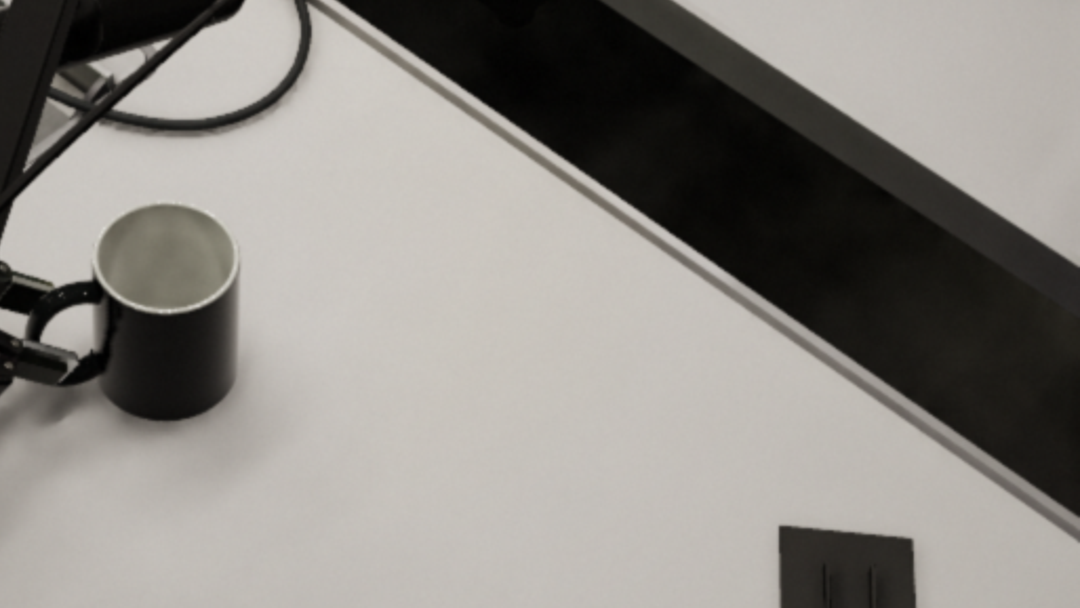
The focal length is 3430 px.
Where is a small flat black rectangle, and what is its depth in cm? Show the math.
Position in the image: (836, 594)
Opposite edges: (779, 585), (915, 599)
Size in pixels = sqrt((915 - 779)**2 + (599 - 585)**2) = 137 px
Real size ~ 7.4 cm
Distance from the camera = focal length * real size / size in pixels = 3430 * 7.4 / 137 = 185.3 cm
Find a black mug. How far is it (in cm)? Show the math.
Position in the image: (175, 352)
Opposite edges: (31, 310), (239, 310)
Size in pixels = 239 - 31 = 208 px
Real size ~ 11.4 cm
Distance from the camera = focal length * real size / size in pixels = 3430 * 11.4 / 208 = 188.0 cm
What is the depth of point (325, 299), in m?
1.988
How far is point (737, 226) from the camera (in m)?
3.016
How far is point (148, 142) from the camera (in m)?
2.062
